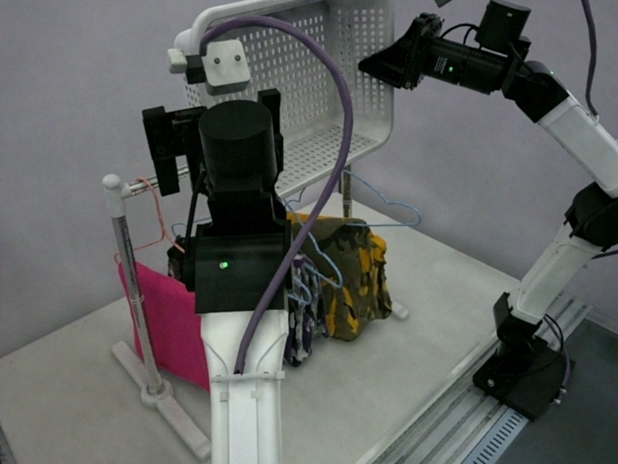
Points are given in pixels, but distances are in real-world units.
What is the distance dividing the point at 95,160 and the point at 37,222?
0.17 m

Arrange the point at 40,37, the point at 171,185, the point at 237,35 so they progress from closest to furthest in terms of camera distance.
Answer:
the point at 171,185 → the point at 237,35 → the point at 40,37

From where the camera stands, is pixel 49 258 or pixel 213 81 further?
pixel 49 258

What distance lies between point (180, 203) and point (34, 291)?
1.256 feet

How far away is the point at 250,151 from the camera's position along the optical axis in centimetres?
36.1

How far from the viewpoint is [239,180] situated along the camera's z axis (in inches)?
14.75

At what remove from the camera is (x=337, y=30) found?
769mm

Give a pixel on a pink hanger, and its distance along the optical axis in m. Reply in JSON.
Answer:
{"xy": [174, 243], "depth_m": 0.775}

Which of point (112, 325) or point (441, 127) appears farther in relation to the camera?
point (441, 127)

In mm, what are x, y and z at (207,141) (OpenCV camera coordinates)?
(-76, -67, 360)

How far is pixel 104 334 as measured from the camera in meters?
1.12

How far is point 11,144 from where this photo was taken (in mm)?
917

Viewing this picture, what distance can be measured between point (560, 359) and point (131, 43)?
3.604 feet

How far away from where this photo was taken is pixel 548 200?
113.5 cm

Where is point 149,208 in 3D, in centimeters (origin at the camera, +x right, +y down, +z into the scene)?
(-39.0, -5.8, 117.6)

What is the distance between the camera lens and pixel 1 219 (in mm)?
958

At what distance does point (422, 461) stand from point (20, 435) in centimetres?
74.4

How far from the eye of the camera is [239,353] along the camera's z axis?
33.4 cm
